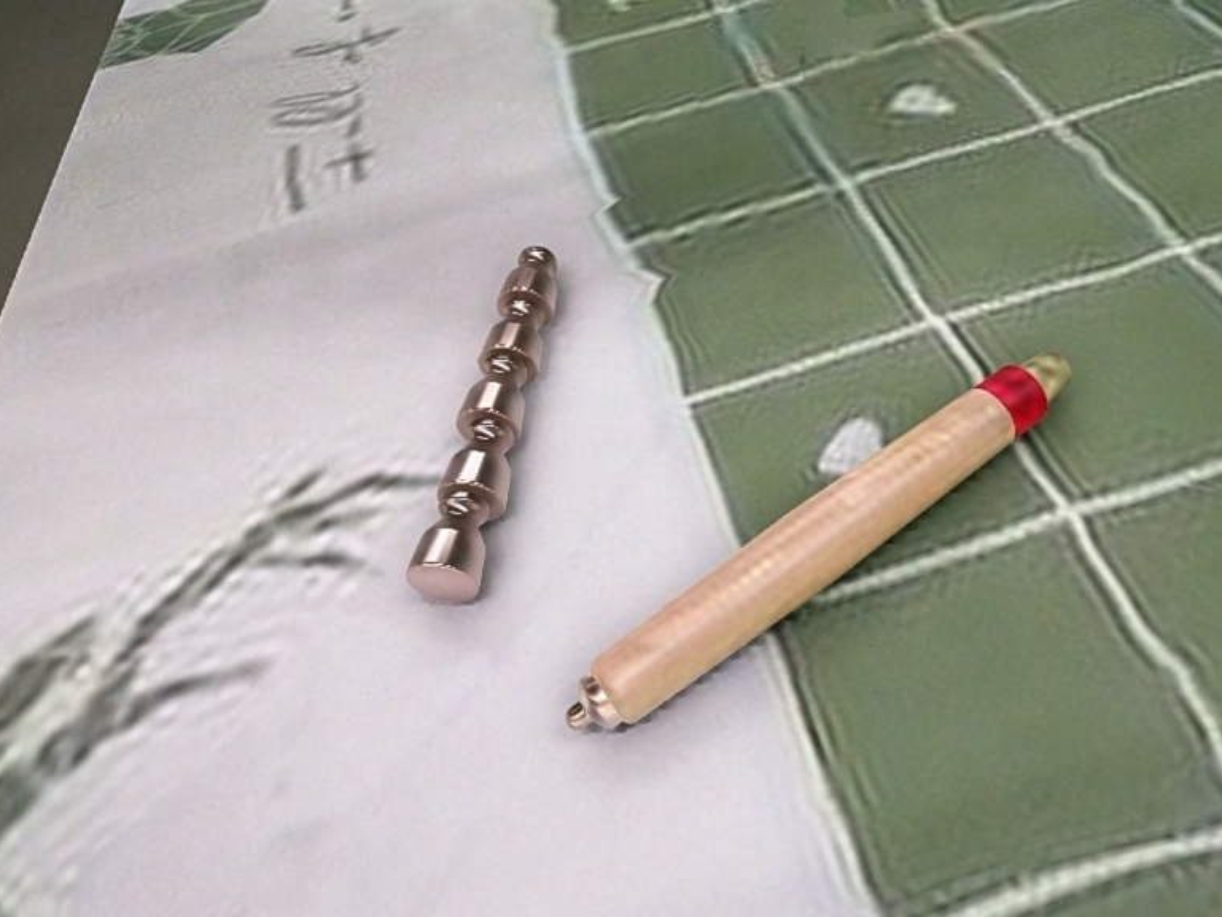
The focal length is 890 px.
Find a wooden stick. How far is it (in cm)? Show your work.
Pixel: (957, 432)
Edge pixels: (566, 721), (1067, 364)
Size in the image = sqrt((1067 - 566)**2 + (721 - 364)**2) = 615 px
True size ~ 9.5 cm
Distance = focal length * true size / size in the image = 890 * 9.5 / 615 = 13.7 cm
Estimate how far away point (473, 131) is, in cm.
23.8
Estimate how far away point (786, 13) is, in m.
0.25
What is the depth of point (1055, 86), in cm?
20.9
